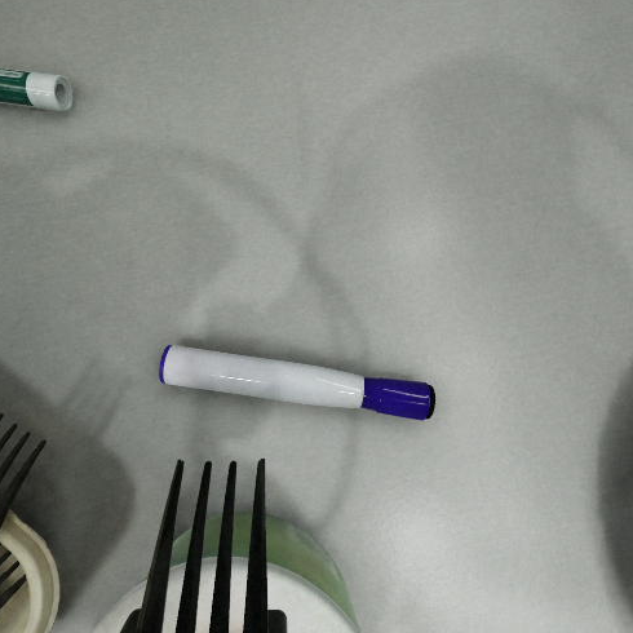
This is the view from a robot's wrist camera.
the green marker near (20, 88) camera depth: 20.6 centimeters
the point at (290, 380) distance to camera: 18.7 centimeters
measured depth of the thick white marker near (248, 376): 18.6 centimeters
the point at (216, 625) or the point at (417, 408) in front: The point at (216, 625)
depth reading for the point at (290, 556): 15.2 centimeters
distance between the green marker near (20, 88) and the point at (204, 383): 18.9 centimeters
